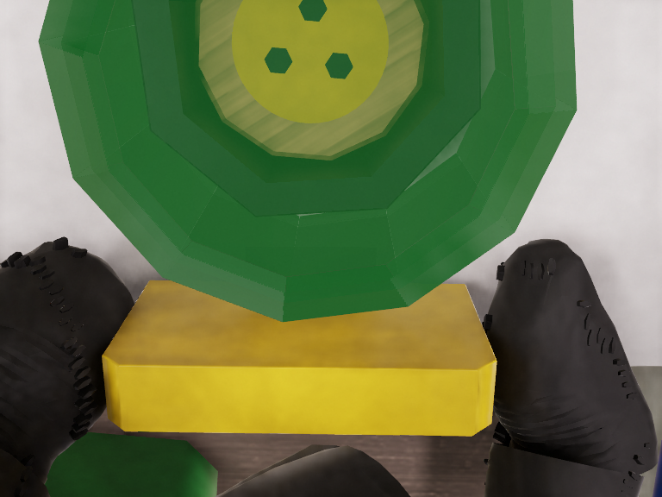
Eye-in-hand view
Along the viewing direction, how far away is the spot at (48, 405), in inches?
4.0in.
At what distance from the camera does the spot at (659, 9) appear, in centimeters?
11.9cm.
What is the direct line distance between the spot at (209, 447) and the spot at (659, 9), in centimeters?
16.0cm.
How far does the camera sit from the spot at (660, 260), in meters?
0.132m.
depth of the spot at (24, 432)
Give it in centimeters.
10.0cm.
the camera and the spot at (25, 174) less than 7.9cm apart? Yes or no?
No.
